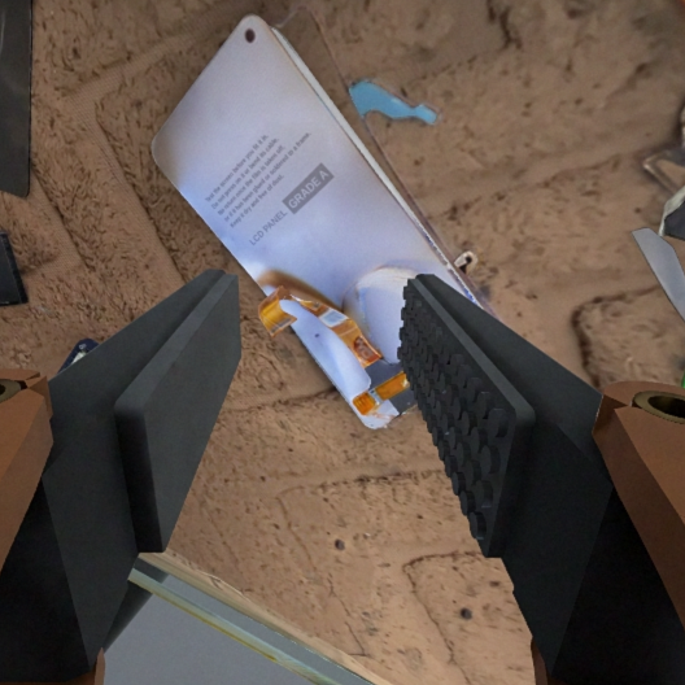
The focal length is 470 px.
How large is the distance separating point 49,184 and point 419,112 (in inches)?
7.63

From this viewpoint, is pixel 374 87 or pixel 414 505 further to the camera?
pixel 414 505

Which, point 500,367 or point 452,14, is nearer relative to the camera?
point 500,367

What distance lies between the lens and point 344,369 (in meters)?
0.22

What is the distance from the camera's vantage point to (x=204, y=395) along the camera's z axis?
7.3cm

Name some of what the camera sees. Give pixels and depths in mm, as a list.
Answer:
- blue film scrap [371,95]: 191 mm
- small dark grey scrap [684,214]: 174 mm
- small grey blade [649,247]: 180 mm
- orange flex cable [279,321]: 157 mm

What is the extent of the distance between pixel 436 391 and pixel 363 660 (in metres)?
0.27

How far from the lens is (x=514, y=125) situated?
182 mm

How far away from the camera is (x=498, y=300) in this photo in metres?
0.20

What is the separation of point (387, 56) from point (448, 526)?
214 millimetres

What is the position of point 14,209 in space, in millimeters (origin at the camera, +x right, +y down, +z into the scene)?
(-183, -74, 255)

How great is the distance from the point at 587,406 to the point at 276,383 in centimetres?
20.2

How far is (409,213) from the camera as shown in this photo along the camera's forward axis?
0.20 metres

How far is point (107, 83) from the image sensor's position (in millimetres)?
220

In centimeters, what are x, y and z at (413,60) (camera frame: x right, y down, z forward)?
(2.7, -10.8, 18.5)

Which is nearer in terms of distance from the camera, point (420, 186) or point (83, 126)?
point (420, 186)

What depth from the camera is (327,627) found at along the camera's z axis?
27.8 cm

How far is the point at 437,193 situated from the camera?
19.6cm
